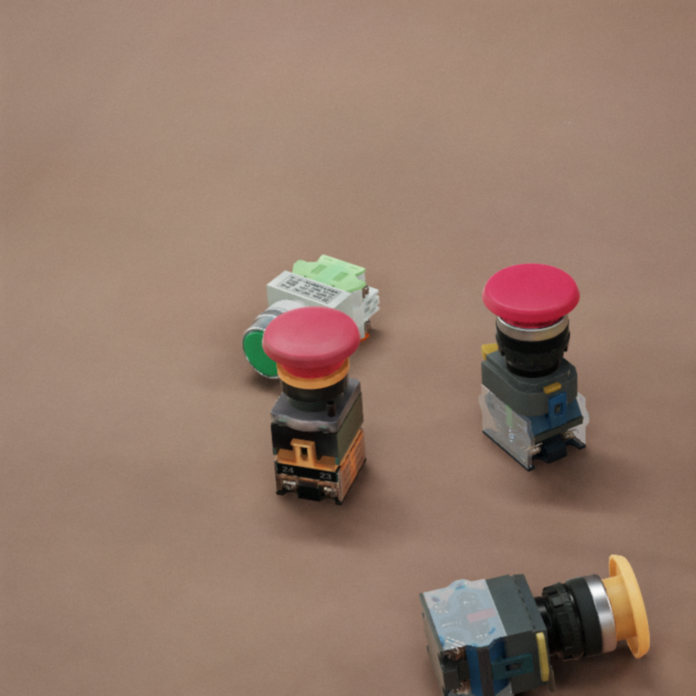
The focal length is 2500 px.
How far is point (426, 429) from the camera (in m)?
1.05
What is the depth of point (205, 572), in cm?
98.3
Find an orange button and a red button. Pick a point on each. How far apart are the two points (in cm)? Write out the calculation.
Orange button: at (522, 633), depth ≈ 89.6 cm
Red button: at (308, 373), depth ≈ 98.4 cm
Difference across the image ≈ 12.1 cm
Depth difference = 98.4 − 89.6 = 8.8 cm
Distance = √(difference across the image² + depth difference²) = √(12.1² + 8.8²) = 15.0 cm
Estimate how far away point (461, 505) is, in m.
1.01
